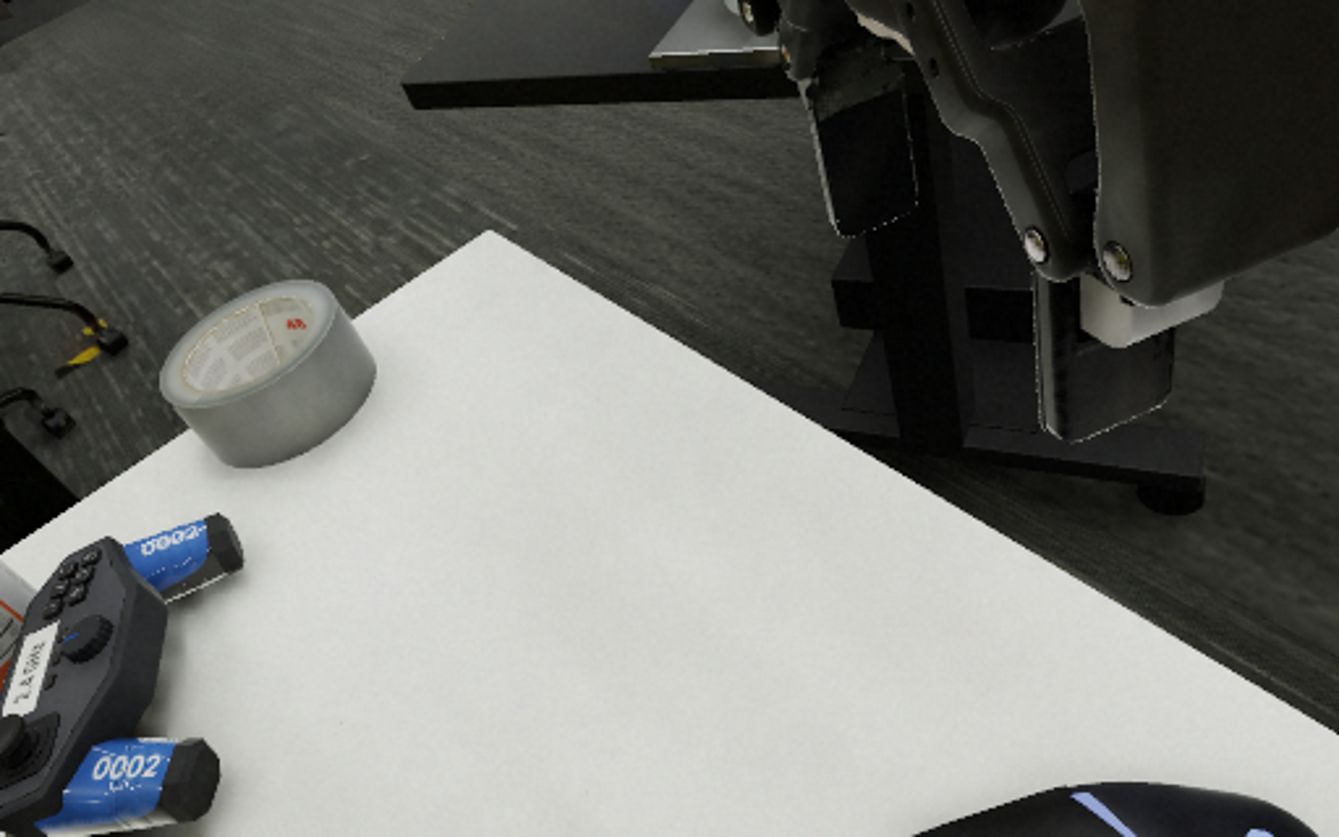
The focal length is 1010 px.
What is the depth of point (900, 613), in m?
0.370
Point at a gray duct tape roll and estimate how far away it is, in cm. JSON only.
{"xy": [275, 388], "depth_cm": 51.5}
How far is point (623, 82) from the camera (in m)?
0.770
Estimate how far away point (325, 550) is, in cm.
48.3
